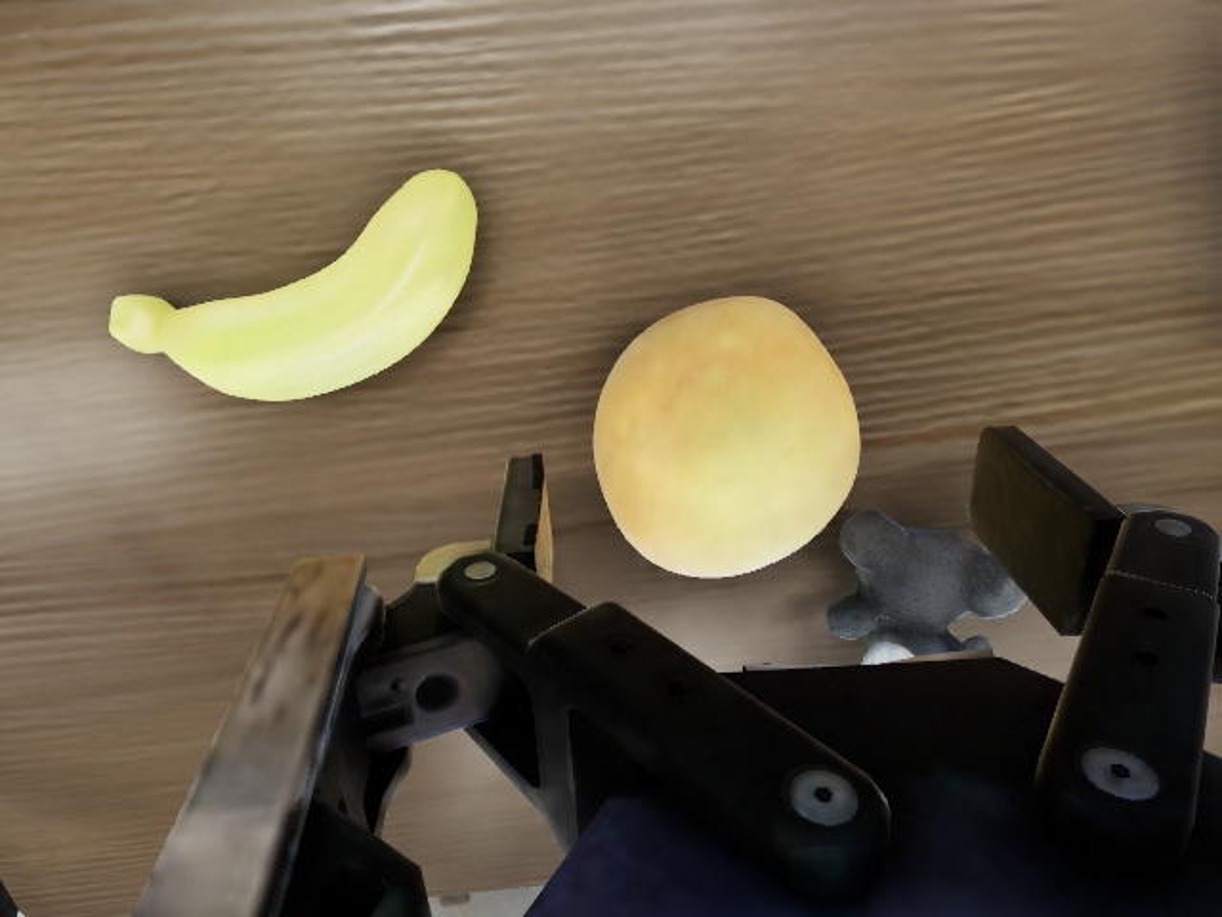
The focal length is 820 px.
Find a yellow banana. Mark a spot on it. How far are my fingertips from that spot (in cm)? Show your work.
Where the fingertips would meet: pixel (749, 456), depth ≈ 16.8 cm
Yellow banana: pixel (432, 247), depth ≈ 18.9 cm
Ahead = object depth − fingertip depth = 18.9 − 16.8 = 2.1 cm
Right of the fingertips ≈ -7.0 cm
Down from the fingertips ≈ -4.8 cm
Total distance = √(ahead² + right² + down²) = √(2.1² + (-7.0)² + (-4.8)²) = 8.7 cm
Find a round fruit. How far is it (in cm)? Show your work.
Pixel: (766, 442)
Opposite edges: (605, 497), (843, 377)
Apparent span = √((843 − 605)² + (497 − 377)²) = 267 px
Real span ≈ 6.1 cm
Distance = focal length × real span ÷ apparent span = 820 × 6.1 ÷ 267 = 18.7 cm
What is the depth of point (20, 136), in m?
0.200
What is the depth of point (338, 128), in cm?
20.1
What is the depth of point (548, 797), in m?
0.103
